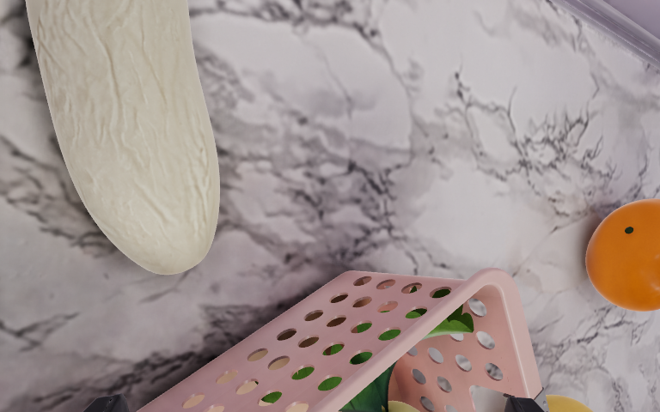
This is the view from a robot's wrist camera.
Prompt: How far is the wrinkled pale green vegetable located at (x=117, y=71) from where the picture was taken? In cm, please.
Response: 17.5

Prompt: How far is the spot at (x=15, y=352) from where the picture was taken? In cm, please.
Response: 19.9

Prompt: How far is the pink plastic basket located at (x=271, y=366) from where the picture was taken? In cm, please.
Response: 25.8

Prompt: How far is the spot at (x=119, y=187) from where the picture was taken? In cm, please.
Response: 18.1

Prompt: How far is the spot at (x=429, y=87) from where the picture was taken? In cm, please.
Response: 31.6

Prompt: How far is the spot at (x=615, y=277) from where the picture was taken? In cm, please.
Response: 39.6

